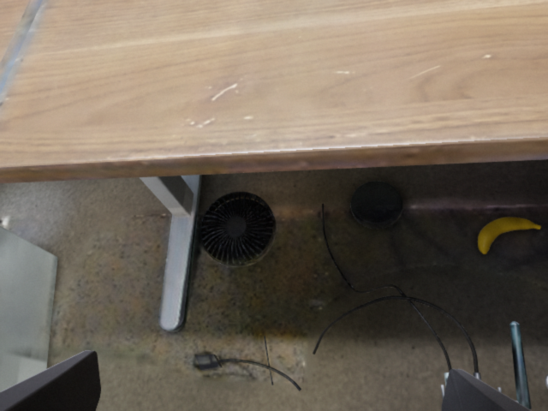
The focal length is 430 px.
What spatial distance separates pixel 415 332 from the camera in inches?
40.31

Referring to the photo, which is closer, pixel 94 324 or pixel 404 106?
pixel 404 106

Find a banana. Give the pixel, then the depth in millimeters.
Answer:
(487, 230), 1067 millimeters

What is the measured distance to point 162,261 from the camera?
122.9 cm

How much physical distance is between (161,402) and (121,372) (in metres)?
0.141

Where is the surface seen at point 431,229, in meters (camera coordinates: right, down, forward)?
(0.416, 0.065, 1.130)

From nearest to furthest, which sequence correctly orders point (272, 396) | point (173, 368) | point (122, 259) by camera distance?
point (272, 396) < point (173, 368) < point (122, 259)

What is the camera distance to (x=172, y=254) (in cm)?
119.3

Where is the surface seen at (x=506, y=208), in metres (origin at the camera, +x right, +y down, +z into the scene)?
(0.610, 0.008, 1.119)

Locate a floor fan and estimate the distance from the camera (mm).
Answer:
(253,226), 1165 mm

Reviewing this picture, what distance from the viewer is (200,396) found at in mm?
1047

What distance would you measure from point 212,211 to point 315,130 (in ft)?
3.011

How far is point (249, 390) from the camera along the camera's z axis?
1033mm

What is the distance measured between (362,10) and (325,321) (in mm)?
878

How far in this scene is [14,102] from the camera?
1.103 ft

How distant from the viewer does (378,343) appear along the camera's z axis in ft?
3.371

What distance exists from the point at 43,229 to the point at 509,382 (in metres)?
1.357

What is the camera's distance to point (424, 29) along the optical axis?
0.966ft

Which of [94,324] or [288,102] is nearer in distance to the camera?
[288,102]
